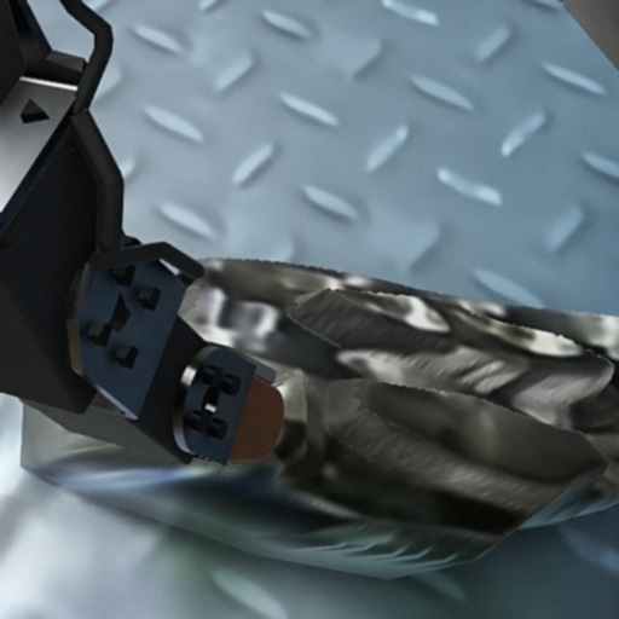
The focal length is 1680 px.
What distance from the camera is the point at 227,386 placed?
0.31 metres

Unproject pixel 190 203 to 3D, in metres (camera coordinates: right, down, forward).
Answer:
(-0.035, -0.032, 0.502)

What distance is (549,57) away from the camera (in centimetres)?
54.4

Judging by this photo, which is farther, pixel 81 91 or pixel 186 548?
pixel 186 548

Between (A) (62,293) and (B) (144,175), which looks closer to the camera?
(A) (62,293)

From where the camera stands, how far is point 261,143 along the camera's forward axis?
520mm

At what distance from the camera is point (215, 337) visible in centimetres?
41.7

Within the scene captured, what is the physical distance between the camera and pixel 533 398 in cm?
40.5

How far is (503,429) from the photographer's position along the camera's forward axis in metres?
0.38

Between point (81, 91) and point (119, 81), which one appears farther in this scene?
point (119, 81)

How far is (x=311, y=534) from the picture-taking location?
0.39 m

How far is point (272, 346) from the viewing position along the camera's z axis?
0.41 m

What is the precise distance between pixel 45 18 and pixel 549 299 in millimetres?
208

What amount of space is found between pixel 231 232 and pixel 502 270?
0.08 meters

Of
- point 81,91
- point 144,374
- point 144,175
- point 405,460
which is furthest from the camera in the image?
point 144,175

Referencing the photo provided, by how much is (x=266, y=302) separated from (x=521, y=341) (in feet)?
0.21

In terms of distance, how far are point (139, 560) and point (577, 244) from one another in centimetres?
16.0

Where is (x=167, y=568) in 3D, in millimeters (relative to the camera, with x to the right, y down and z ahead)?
(-35, 63, 411)

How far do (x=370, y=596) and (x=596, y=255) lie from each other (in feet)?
0.44

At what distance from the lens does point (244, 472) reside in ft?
1.27

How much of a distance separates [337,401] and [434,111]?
158mm

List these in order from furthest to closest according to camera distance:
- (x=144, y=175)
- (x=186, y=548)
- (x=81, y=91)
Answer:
1. (x=144, y=175)
2. (x=186, y=548)
3. (x=81, y=91)

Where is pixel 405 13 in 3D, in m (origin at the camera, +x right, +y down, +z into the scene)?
(0.032, -0.099, 0.563)
